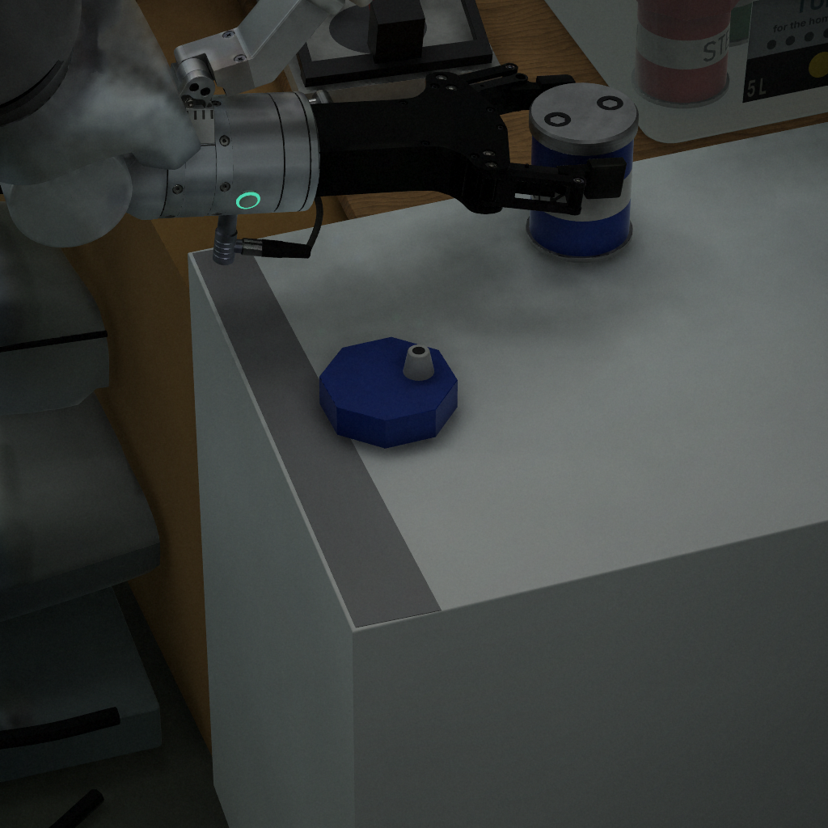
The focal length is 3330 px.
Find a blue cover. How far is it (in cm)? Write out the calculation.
Location: (378, 386)
Endpoints: (321, 407), (456, 377)
Size in the image = √((456 − 321)² + (407 − 377)²) = 138 px
Actual size ≈ 6.4 cm
Depth = focal length × actual size / size in the image = 3330 × 6.4 / 138 = 154.4 cm
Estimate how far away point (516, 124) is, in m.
1.78
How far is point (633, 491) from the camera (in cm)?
150.6
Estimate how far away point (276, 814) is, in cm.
169.6
